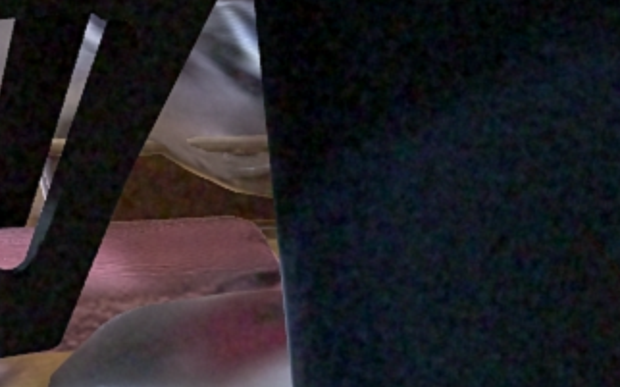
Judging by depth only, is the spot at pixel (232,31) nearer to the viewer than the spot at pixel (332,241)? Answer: No
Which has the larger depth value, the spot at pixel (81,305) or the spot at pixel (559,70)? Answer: The spot at pixel (81,305)
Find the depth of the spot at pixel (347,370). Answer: Approx. 0.217 m
